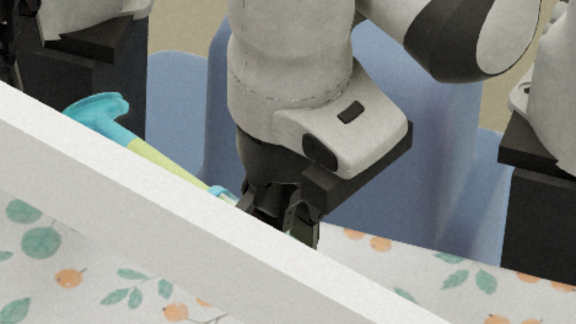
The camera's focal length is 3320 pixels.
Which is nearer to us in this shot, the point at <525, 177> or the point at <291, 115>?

the point at <291, 115>

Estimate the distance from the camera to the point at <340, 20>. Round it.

about 2.3 m

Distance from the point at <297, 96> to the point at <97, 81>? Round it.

about 0.5 m

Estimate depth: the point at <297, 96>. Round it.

about 2.3 m

